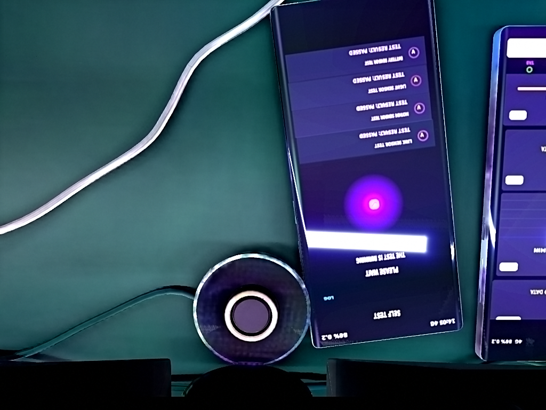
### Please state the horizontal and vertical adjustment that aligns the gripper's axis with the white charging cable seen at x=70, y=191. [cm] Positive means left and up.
[9.1, 4.8]

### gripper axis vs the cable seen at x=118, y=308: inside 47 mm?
no

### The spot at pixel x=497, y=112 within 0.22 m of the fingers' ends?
yes

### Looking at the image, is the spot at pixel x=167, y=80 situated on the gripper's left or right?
left

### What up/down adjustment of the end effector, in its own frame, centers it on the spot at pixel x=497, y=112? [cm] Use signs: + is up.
8.4

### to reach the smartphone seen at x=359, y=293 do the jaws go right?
yes

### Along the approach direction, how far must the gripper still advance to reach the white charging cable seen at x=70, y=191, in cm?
9.9

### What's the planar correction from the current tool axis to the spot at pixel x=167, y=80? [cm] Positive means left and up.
[4.4, 10.1]

